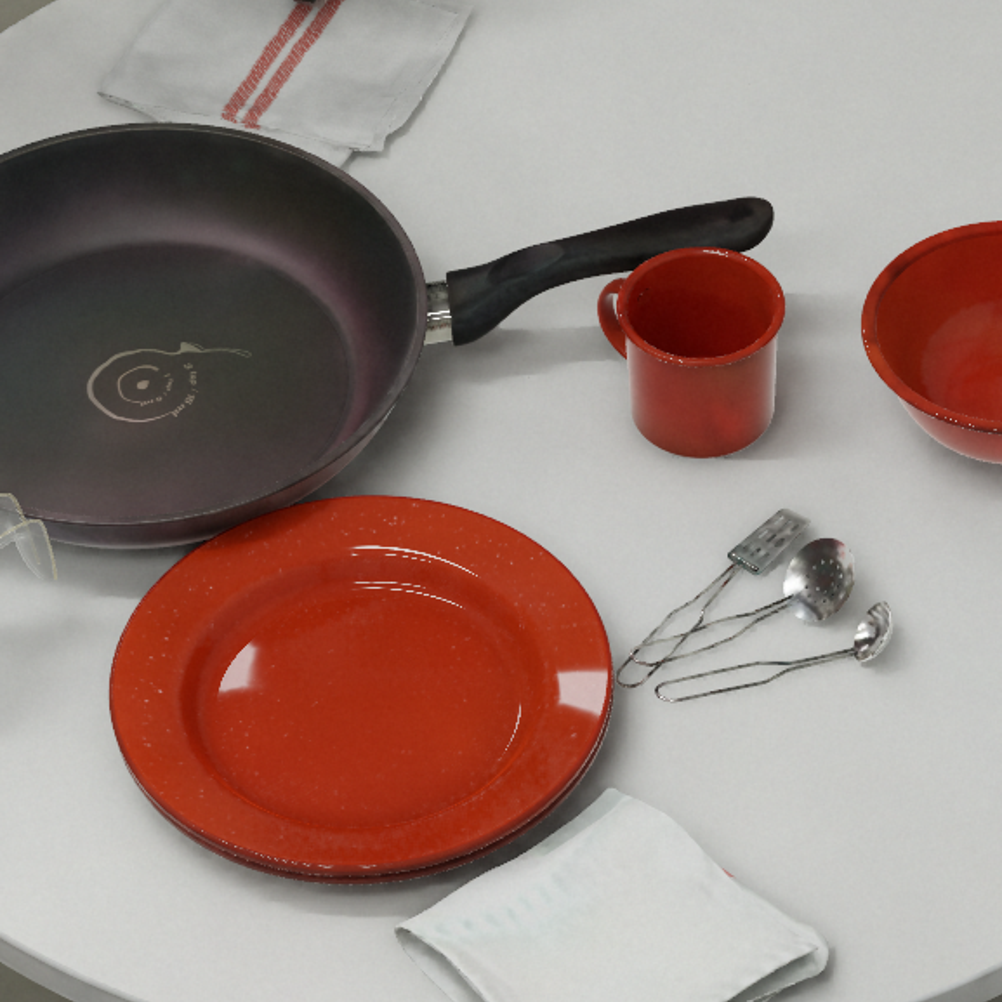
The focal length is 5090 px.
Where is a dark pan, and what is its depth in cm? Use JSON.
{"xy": [153, 263], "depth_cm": 286.9}
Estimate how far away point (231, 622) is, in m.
2.668
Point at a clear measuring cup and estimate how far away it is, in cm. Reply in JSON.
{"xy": [39, 547], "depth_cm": 264.2}
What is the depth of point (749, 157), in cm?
294.4
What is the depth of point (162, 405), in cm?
279.4
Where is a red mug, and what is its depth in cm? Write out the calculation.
Location: (714, 327)
Edge pixels: (671, 250), (740, 449)
Span in pixels = √((740 − 671)² + (449 − 250)²) = 211 px
Physical span ≈ 11.5 cm
Distance from the camera = focal length × physical span / span in pixels = 5090 × 11.5 / 211 = 277.4 cm
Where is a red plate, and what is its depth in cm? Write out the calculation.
Location: (283, 641)
Edge pixels: (109, 685), (613, 685)
Span in pixels = 613 − 109 = 504 px
Physical span ≈ 25.8 cm
Distance from the camera = focal length × physical span / span in pixels = 5090 × 25.8 / 504 = 260.6 cm
